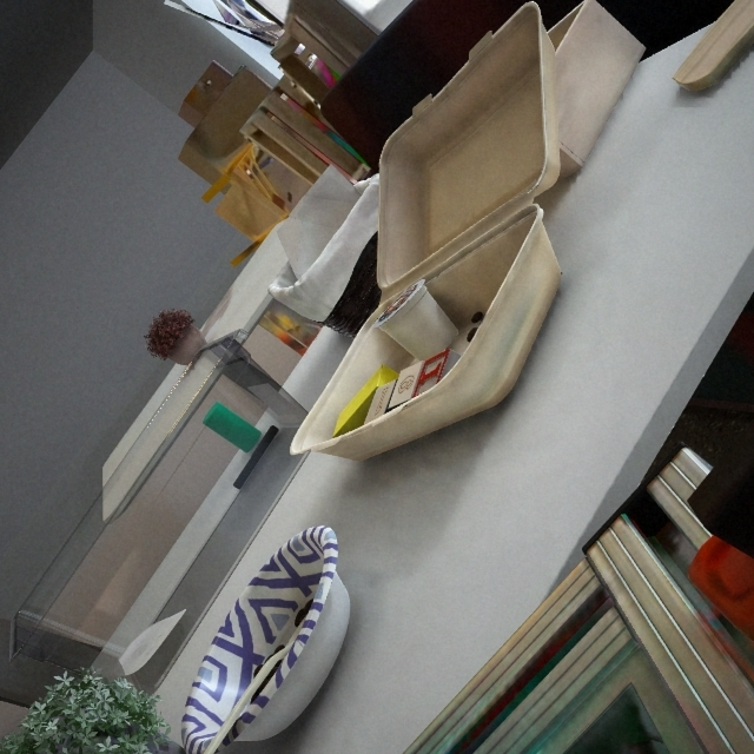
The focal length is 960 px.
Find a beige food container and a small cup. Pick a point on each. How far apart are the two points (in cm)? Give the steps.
Beige food container: pixel (480, 240), depth ≈ 65.4 cm
Small cup: pixel (432, 332), depth ≈ 68.7 cm
Difference across the image ≈ 6.8 cm
Depth difference = 68.7 - 65.4 = 3.3 cm
Total distance = √(difference across the image² + depth difference²) = √(6.8² + 3.3²) = 7.6 cm
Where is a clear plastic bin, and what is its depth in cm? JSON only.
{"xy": [196, 501], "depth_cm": 80.7}
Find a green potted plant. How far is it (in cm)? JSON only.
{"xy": [91, 734], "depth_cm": 51.6}
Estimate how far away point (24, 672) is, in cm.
203.7
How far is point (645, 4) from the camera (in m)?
1.503
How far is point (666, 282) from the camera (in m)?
0.488
